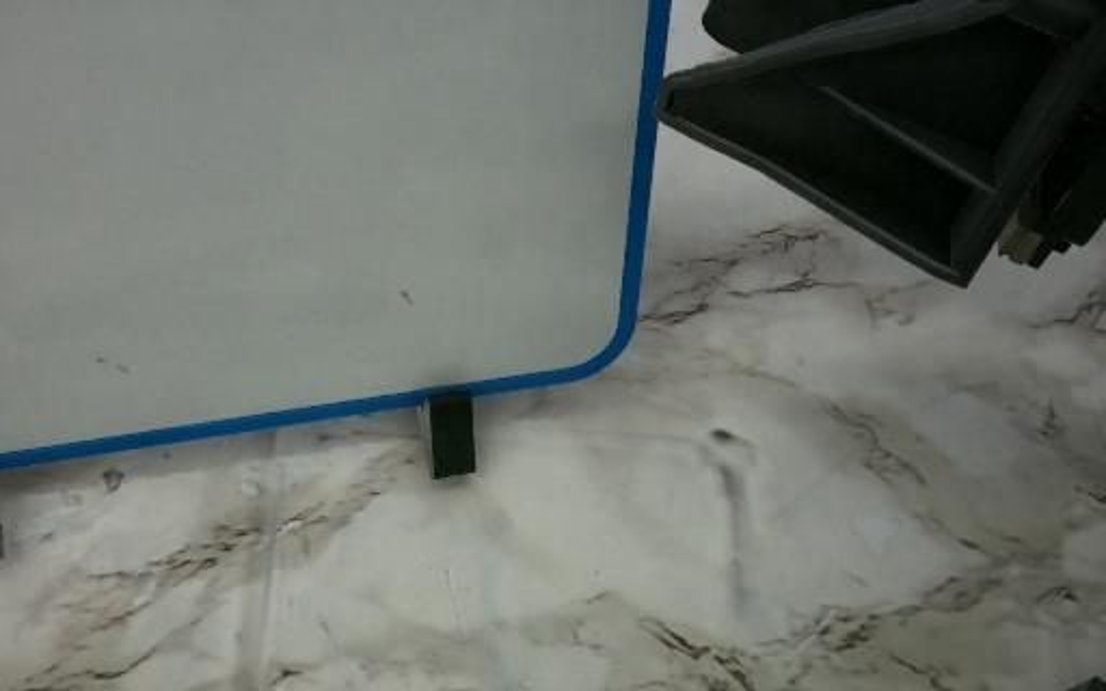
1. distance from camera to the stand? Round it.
40 cm
